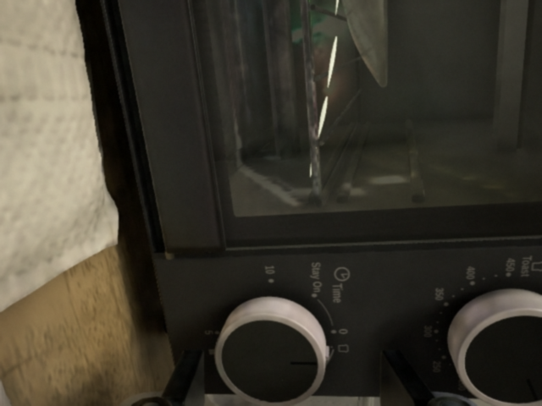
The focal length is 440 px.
<question>What's the length of the vector from point (235, 261) to point (465, 335)? Report lengths in cm.</question>
<answer>8.7</answer>
<question>Of point (465, 335) and point (347, 364), which sits deeper in the scene?</question>
<answer>point (347, 364)</answer>
<question>Please compute the straight-line distance between point (209, 325) and point (347, 364). Report lengths in cm.</question>
<answer>5.9</answer>
